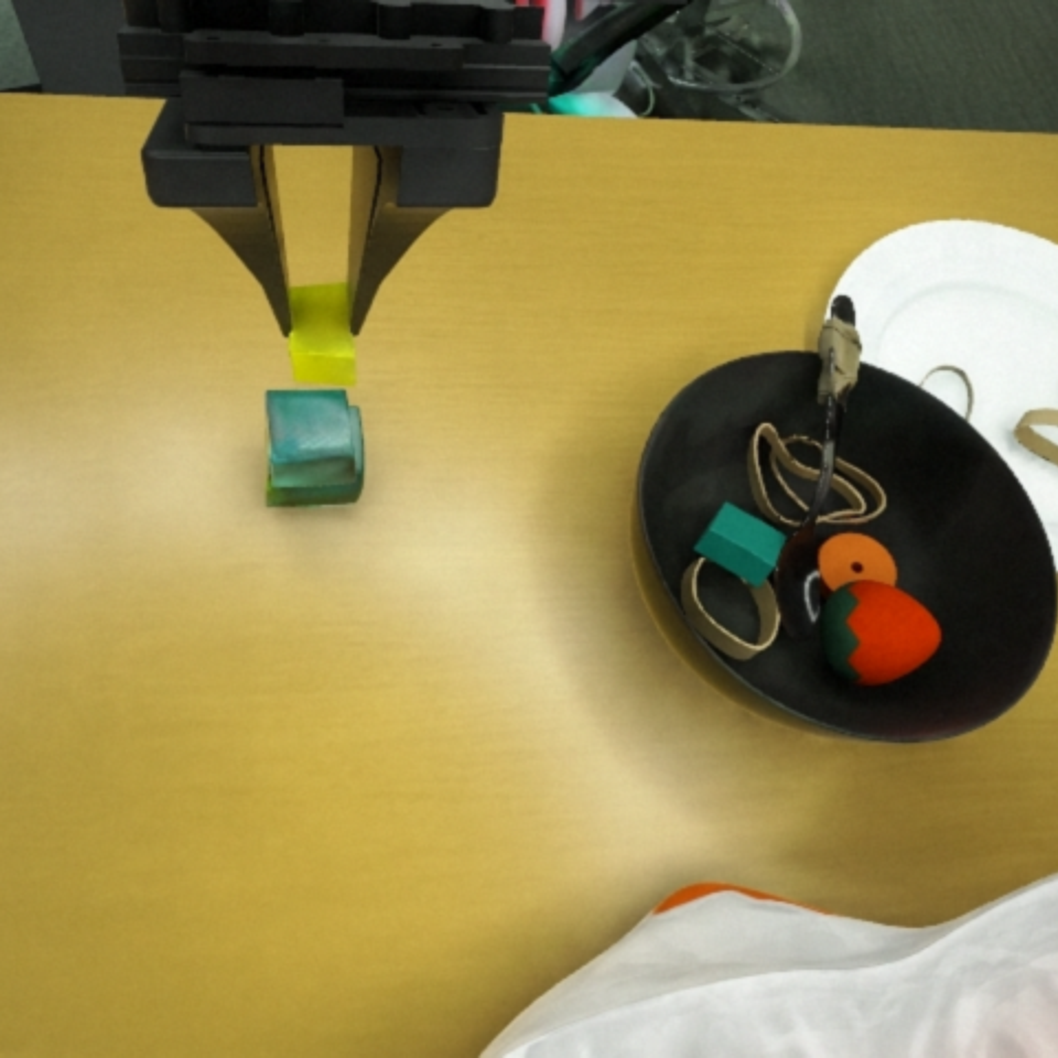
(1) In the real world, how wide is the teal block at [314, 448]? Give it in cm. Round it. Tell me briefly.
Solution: 3cm, roughly.
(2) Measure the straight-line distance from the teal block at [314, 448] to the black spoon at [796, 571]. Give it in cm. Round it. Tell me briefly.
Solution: approx 23cm
